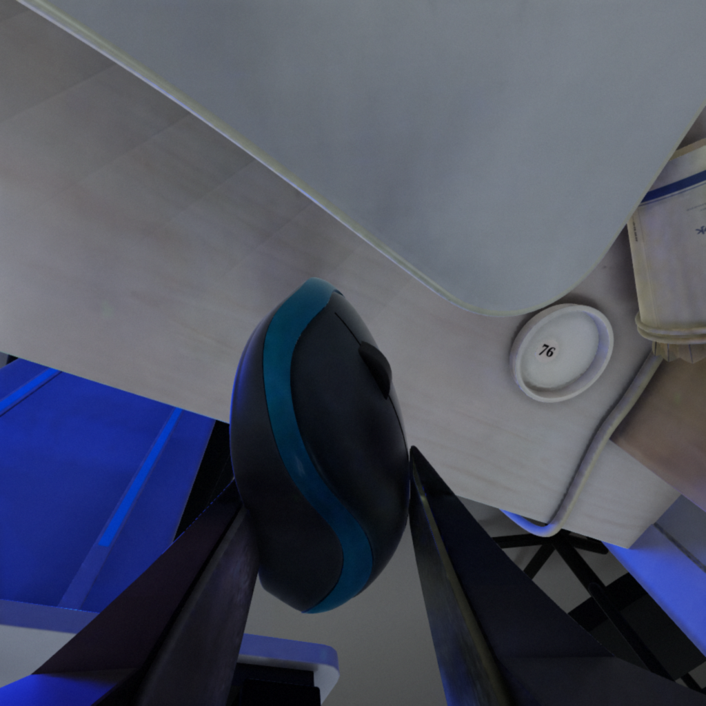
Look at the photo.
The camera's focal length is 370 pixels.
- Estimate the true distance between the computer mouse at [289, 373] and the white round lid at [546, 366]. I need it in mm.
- 226mm
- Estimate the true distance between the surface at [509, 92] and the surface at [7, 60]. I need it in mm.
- 199mm
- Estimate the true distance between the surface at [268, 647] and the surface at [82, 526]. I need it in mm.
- 278mm
